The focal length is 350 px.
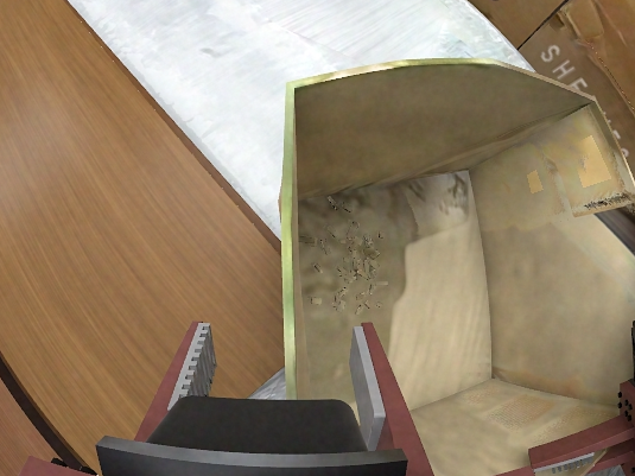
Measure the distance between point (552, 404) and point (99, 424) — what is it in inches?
16.68

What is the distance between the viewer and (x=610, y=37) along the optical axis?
0.555 meters

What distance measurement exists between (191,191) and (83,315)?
169 mm

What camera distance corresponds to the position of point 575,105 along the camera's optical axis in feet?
0.596

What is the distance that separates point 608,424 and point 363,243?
24.0 centimetres

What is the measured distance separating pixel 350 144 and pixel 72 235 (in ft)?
0.954

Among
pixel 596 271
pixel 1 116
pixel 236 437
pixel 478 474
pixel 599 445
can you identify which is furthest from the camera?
pixel 1 116

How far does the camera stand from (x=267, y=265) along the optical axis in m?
0.334

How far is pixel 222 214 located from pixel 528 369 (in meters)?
0.326

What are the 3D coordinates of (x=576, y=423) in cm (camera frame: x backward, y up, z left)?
(-18.0, -13.0, -18.9)

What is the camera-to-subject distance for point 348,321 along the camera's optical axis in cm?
29.2

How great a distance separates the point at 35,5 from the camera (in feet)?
1.046

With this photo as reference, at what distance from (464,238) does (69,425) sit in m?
0.454

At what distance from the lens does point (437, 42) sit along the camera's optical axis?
0.482 m

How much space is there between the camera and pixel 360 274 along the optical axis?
295mm

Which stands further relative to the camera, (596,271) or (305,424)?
(596,271)

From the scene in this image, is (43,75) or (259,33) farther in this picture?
(259,33)

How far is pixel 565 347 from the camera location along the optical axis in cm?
22.7

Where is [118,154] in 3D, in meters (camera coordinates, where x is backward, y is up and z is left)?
(-0.320, 0.089, 0.208)

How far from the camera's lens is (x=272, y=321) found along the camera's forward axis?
0.327 meters

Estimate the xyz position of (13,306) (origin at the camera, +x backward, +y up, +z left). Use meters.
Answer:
(-0.273, -0.073, 0.327)

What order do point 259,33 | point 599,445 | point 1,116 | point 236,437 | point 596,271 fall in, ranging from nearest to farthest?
point 236,437 < point 599,445 < point 596,271 < point 1,116 < point 259,33

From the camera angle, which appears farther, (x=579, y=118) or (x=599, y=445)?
(x=579, y=118)
